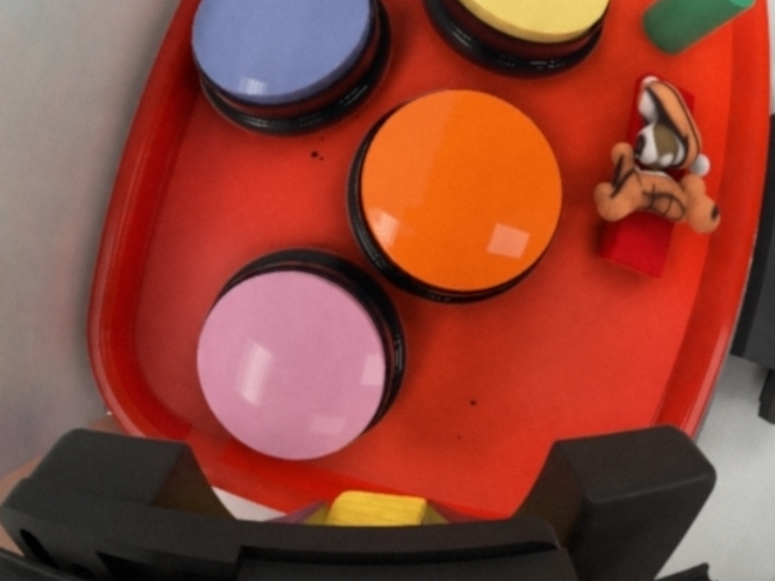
1. Do you need to move left to be aligned with the pink button at pixel column 300, row 331? Yes or no?
Yes
2. Can you tell how far the orange button at pixel column 426, row 201 is from the camera? I need it in millimetres.
140 mm
3. In the gripper's camera frame: up or down to point at the pink button at pixel column 300, row 331?
Up
4. How far away is the green cylinder block at pixel column 681, row 8 from the hand's fingertips? I need it in millimetres.
241 mm
5. Is the arm lined up on the orange button at pixel column 426, row 201, give or take 48 mm? Yes or no?
No
6. Give me the depth of the blue button at pixel column 296, row 35. I need it in millimetres.
138 mm
7. From the end effector's own viewpoint, up or down to point at the blue button at pixel column 296, row 35?
Up
